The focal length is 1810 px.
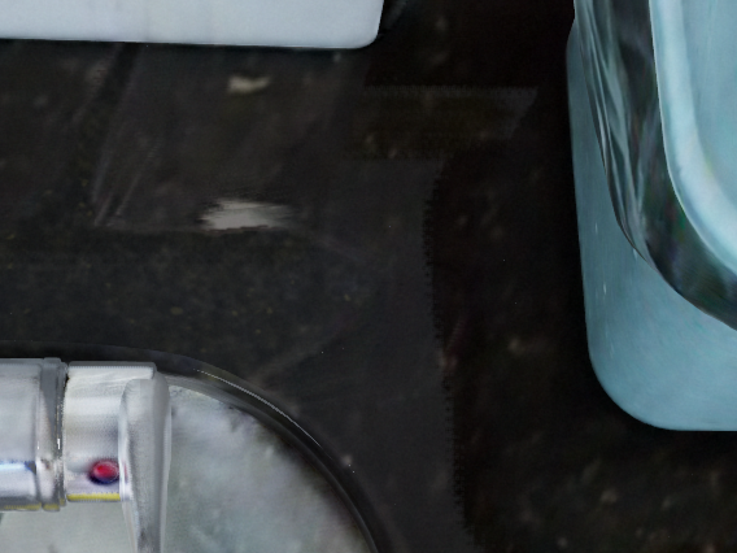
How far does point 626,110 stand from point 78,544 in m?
0.258

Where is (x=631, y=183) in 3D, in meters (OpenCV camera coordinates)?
(0.076, -0.027, 0.527)

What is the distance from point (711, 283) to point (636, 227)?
0.031m

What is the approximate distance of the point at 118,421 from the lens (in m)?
0.567

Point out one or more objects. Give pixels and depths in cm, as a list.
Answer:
- silver tap handle (129, 451): 55.1 cm

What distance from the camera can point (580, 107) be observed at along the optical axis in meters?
0.680

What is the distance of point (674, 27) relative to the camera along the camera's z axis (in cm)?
50.9

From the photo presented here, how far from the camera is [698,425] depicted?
658 millimetres

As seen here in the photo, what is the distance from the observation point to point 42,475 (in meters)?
0.566

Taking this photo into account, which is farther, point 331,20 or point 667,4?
point 331,20

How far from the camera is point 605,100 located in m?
0.543

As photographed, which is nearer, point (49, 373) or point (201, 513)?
point (49, 373)

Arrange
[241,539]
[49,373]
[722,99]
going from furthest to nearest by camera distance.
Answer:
[241,539]
[49,373]
[722,99]

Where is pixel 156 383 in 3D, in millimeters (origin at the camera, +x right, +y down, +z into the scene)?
(-68, 34, 576)

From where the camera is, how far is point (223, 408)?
0.673 m

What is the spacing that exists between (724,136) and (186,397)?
0.860 feet

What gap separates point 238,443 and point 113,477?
10.4 centimetres

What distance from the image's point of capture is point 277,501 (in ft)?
2.174
